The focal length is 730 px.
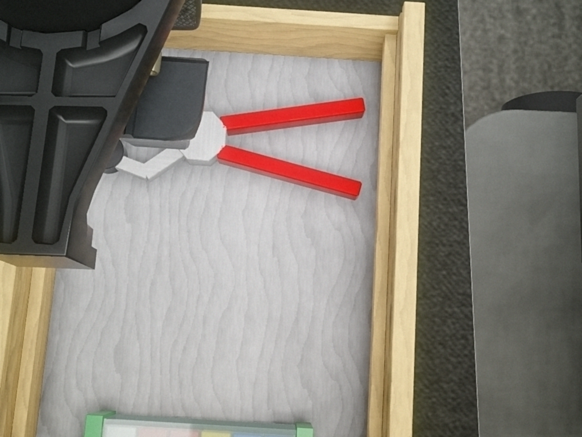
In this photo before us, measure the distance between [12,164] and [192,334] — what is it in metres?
0.152

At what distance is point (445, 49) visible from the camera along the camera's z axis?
384mm

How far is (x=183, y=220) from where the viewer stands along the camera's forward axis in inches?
12.40

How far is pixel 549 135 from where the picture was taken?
37.66 inches

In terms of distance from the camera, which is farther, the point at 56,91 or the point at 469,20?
the point at 469,20

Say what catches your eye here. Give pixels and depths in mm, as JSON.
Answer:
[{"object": "nippers", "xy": [203, 151], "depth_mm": 310}]

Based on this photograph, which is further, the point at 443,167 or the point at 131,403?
the point at 443,167

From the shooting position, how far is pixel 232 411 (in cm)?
30.1

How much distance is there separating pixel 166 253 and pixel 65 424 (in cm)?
8.1

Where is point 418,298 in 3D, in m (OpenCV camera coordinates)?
(0.063, 0.040, 0.360)

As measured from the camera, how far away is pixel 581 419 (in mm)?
891

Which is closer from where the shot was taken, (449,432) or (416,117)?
(416,117)

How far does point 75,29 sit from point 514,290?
2.721ft

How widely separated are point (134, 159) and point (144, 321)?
0.233 ft

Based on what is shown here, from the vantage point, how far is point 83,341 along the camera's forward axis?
12.00 inches

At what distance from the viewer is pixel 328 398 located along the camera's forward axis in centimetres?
30.2

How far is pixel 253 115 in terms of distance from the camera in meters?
0.314

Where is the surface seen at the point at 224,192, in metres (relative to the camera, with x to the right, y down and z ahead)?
(-0.029, -0.011, 0.317)
